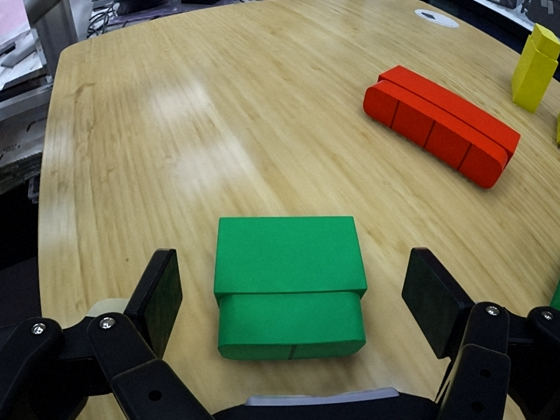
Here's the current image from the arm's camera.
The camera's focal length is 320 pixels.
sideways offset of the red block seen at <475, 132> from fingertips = 6 inches right
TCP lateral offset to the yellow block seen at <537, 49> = 12 inches right
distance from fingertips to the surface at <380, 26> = 18 inches
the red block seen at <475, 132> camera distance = 8 inches
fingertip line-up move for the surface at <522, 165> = 9 inches right, then 1 inch up
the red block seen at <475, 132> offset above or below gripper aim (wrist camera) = 2 inches up
